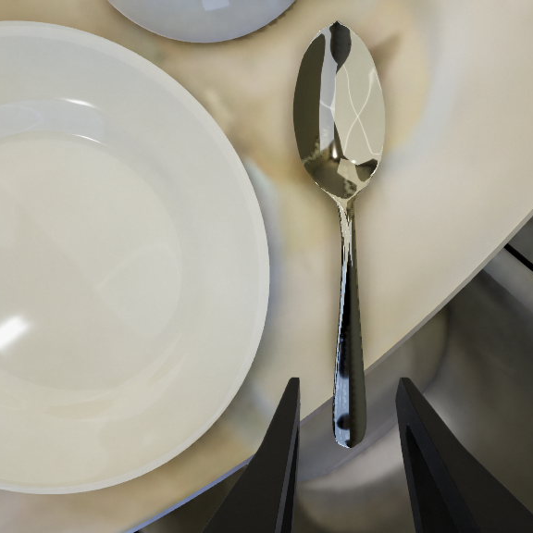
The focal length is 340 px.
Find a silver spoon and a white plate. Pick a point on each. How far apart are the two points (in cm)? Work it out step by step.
Silver spoon: pixel (331, 119), depth ≈ 15.7 cm
White plate: pixel (131, 231), depth ≈ 15.8 cm
Difference in the image plane ≈ 10.8 cm
Depth difference = 15.8 - 15.7 = 0.1 cm
Distance = √(difference in the image plane² + depth difference²) = √(10.8² + 0.1²) = 10.8 cm
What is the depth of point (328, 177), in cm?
15.4
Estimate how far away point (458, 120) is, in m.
0.159
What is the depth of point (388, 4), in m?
0.155
